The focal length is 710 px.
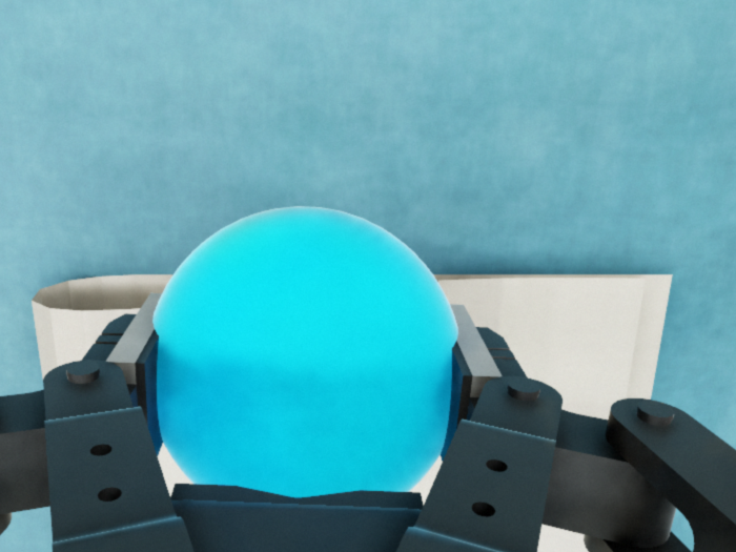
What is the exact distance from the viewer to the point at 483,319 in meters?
0.255

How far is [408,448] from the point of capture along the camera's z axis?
12.2 cm

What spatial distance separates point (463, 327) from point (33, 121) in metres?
0.170

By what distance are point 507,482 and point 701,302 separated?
8.34 inches

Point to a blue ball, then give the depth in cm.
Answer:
(304,392), 11.3 cm

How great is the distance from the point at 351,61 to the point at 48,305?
13.0 cm

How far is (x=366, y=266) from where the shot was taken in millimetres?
123

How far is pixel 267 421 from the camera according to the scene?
0.113m

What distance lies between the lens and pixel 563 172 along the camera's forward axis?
0.813 ft

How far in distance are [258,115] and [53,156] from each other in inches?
2.80

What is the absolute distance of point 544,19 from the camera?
23.2 cm

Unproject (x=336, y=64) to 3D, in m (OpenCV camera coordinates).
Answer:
(-0.011, -0.068, 0.232)

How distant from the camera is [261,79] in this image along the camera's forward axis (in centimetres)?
23.2

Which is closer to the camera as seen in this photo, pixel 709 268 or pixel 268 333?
pixel 268 333

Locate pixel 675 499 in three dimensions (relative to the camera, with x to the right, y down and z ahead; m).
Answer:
(0.040, 0.029, 0.096)

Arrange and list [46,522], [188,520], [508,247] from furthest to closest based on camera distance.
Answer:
[46,522] > [508,247] > [188,520]

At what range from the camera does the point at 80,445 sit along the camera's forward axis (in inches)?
3.20

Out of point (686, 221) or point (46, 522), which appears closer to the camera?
point (686, 221)
